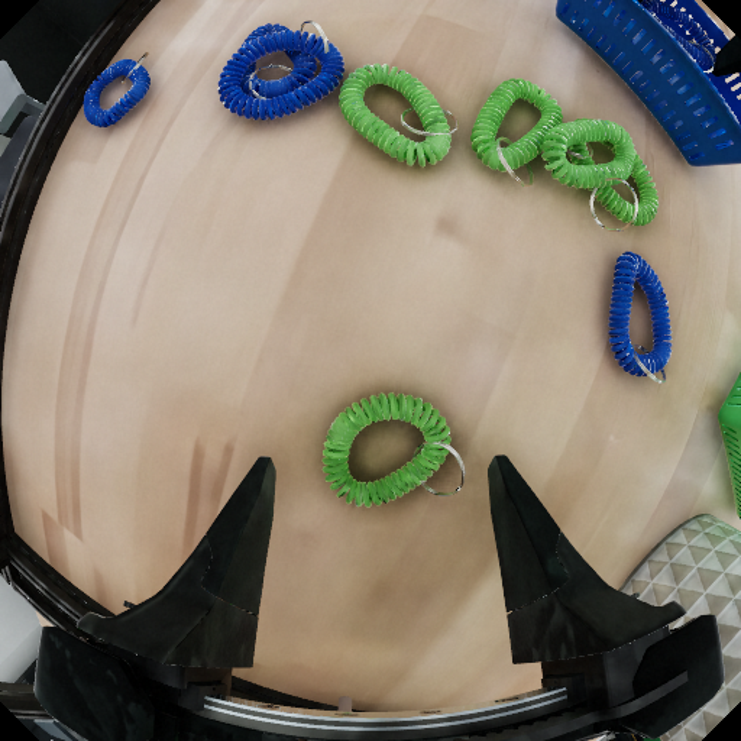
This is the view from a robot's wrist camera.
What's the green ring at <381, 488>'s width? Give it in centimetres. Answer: 5.2 cm.
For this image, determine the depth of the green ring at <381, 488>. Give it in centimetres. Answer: 13.1 cm.
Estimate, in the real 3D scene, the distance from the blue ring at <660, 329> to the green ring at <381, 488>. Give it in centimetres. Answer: 15.1 cm.
